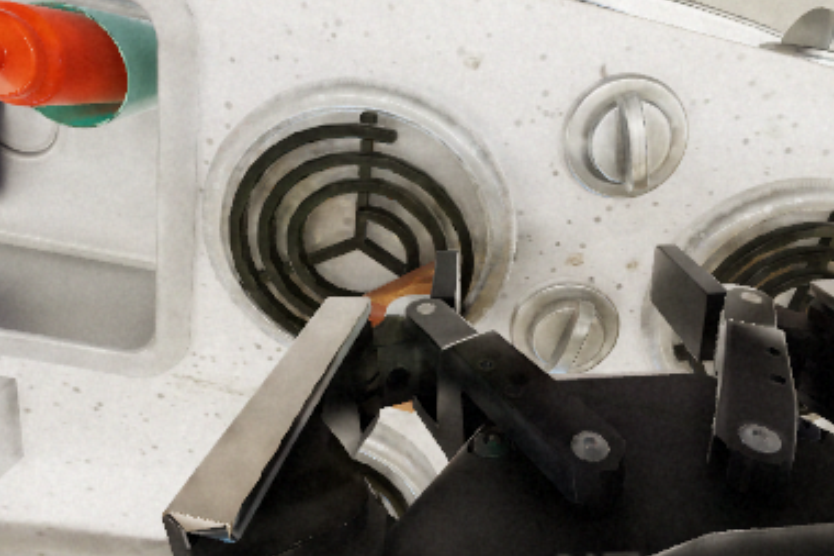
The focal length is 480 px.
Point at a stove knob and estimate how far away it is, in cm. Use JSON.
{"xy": [626, 148], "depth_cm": 19.2}
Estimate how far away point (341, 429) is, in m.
0.10
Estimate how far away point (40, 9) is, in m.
0.17
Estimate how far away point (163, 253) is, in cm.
21.5
